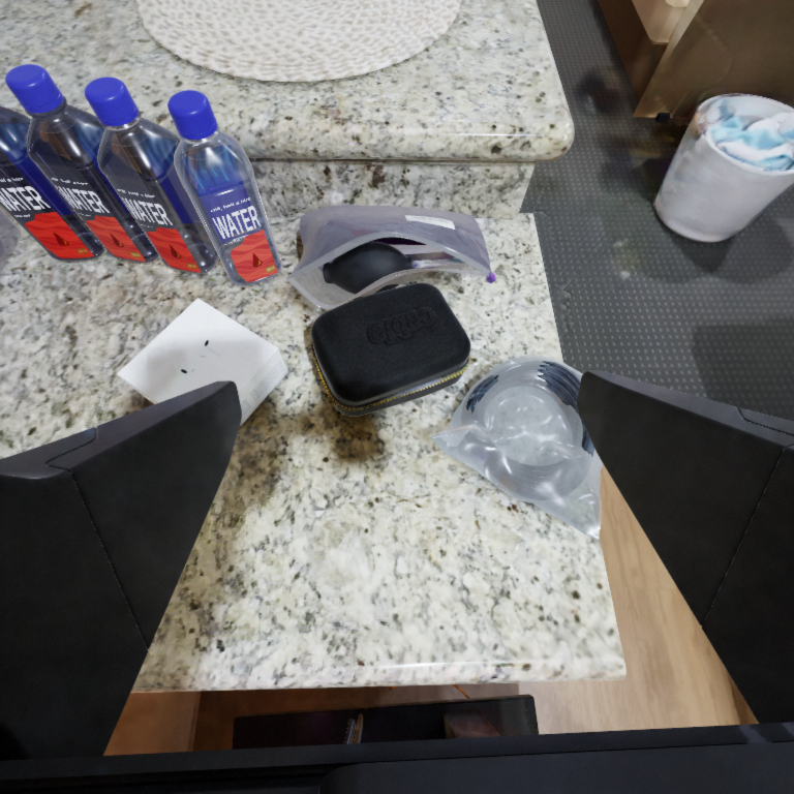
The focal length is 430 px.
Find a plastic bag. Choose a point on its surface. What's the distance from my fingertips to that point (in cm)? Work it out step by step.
Where the fingertips would meet: at (410, 396), depth ≈ 11.0 cm
Plastic bag: at (427, 227), depth ≈ 40.3 cm
Forward = object depth - fingertip depth = 40.3 - 11.0 = 29.3 cm
Right of the fingertips ≈ 2.5 cm
Down from the fingertips ≈ -15.9 cm
Distance = sqrt(forward^2 + right^2 + down^2) = sqrt(29.3^2 + 2.5^2 + (-15.9)^2) = 33.4 cm
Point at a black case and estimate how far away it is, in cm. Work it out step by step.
Position in the image: (368, 364)
Edges: (318, 371), (460, 324)
Size in the image = sqrt((460 - 318)^2 + (371 - 324)^2) = 150 px
Real size ≈ 13.5 cm
Depth = focal length * real size / size in the image = 430 * 13.5 / 150 = 38.7 cm
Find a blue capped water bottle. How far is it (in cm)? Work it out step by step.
Position in the image: (242, 255)
Edges: (199, 139), (268, 278)
Size in the image = sqrt((268 - 199)^2 + (278 - 139)^2) = 155 px
Real size ≈ 14.7 cm
Depth = focal length * real size / size in the image = 430 * 14.7 / 155 = 40.8 cm
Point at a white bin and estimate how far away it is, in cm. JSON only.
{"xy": [735, 176], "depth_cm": 140.3}
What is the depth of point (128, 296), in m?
0.463
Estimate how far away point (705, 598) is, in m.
0.074
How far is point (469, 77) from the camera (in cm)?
45.0
